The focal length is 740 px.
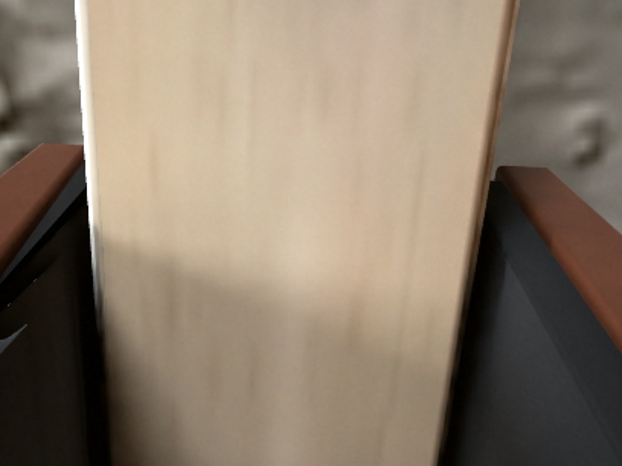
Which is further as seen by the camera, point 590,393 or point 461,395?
point 461,395

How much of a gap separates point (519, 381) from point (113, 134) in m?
0.028

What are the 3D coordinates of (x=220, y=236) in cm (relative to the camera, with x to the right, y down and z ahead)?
(-0.6, 0.0, 4.7)

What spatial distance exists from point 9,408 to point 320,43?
0.025 m

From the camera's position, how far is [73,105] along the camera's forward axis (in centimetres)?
10.0

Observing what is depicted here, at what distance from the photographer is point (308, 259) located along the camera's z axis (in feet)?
0.154

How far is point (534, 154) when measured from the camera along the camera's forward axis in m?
0.103

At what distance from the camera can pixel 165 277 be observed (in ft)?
0.157

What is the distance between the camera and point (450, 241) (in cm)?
4.6

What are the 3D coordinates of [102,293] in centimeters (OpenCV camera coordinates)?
(-1.4, 0.4, 4.9)

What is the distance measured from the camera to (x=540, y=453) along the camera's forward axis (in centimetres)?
4.1

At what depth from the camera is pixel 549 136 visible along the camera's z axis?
0.102m

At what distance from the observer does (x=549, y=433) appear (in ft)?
0.129

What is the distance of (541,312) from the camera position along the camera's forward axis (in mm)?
42

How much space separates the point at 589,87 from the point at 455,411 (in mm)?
58

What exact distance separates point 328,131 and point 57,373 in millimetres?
22

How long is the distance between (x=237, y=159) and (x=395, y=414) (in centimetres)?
2.1

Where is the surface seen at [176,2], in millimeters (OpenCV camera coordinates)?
(-8, -13, 41)
